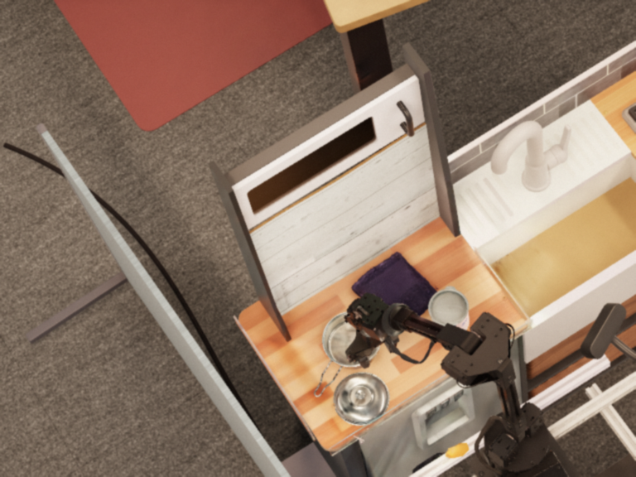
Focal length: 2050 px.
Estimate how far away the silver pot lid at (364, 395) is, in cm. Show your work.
Physical span: about 9.1 cm
Opposite edges: (337, 412), (384, 383)
Span in the image = sqrt((384 - 337)^2 + (412 - 383)^2) = 55 px
Distance from the camera = focal length * physical span / span in the image = 2050 * 9.1 / 55 = 339.2 cm
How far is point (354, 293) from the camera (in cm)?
338.3
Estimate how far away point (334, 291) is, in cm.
338.8
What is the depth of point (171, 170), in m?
4.107
